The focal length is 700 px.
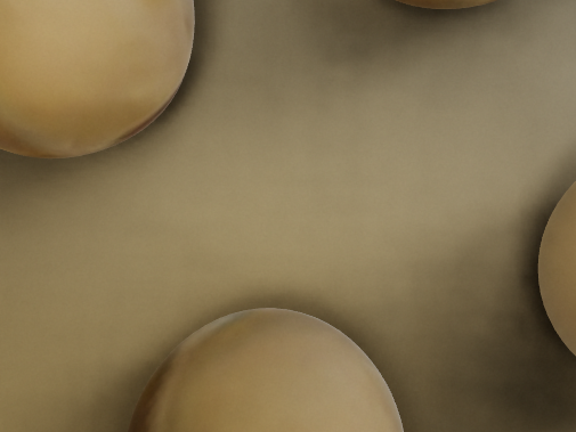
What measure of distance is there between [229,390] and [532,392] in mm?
70

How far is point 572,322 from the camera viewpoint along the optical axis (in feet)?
0.419

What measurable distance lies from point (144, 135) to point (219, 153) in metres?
0.017

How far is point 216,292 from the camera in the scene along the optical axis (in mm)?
152

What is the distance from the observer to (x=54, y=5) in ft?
0.397

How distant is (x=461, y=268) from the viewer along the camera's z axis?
0.153 m

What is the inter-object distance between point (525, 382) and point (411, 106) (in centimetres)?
6.5

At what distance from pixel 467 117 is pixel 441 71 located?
12 millimetres

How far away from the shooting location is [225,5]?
161 mm

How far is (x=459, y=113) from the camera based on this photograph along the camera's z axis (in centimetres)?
15.8

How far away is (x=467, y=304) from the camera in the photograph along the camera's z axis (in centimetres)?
15.2

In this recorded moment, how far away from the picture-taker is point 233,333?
0.414ft

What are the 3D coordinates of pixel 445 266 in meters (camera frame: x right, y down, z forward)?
(0.034, 0.011, 0.153)

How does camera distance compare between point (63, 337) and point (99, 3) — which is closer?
point (99, 3)

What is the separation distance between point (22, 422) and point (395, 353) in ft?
0.263

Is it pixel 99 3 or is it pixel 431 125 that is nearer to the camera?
pixel 99 3

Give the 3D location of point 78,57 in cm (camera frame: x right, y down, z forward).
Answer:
(-3.7, -2.8, 12.4)

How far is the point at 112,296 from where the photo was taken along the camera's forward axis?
5.97 inches

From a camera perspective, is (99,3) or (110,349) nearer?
(99,3)

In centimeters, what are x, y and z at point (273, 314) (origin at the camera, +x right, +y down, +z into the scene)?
(-0.3, 1.8, 13.2)

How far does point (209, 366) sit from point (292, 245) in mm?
41
